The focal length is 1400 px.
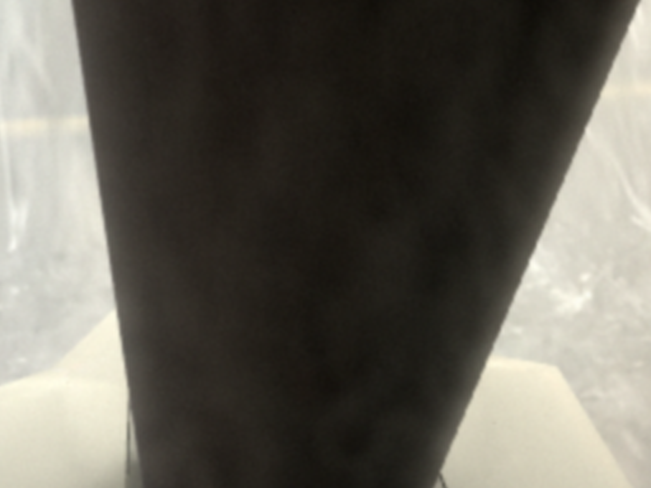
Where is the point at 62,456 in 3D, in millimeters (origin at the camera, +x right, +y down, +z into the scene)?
(-18, 14, 94)

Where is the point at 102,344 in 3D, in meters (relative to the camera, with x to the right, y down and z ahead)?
(-0.019, 0.008, 0.117)

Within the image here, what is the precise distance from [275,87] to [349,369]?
0.020 m

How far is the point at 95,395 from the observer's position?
0.103 metres

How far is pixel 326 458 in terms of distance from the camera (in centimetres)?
6.5

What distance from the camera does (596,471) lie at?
0.306ft

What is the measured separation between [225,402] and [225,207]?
0.017 meters

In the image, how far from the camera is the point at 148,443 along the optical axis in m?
0.076

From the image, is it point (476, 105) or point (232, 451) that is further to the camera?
point (232, 451)

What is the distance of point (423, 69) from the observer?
0.039 meters

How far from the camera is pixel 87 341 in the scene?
0.118 meters

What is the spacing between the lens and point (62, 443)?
96 millimetres

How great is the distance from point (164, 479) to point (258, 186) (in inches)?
1.47

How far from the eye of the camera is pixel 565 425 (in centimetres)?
9.9

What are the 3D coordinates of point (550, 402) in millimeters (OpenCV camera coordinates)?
(15, 11, 102)

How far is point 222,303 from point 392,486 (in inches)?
0.92

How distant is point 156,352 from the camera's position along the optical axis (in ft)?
0.203
